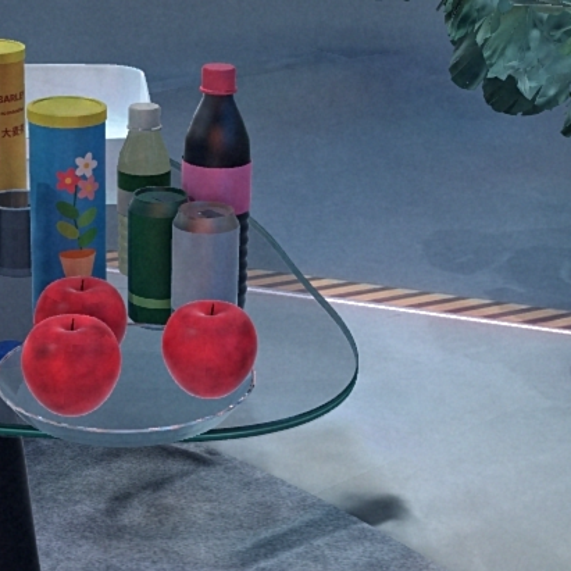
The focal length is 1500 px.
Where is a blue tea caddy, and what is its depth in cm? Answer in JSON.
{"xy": [67, 210], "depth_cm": 126.8}
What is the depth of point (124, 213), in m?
1.421
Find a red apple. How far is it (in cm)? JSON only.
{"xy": [204, 357], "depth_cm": 115.5}
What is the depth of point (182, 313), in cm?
117.4
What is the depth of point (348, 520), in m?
1.795
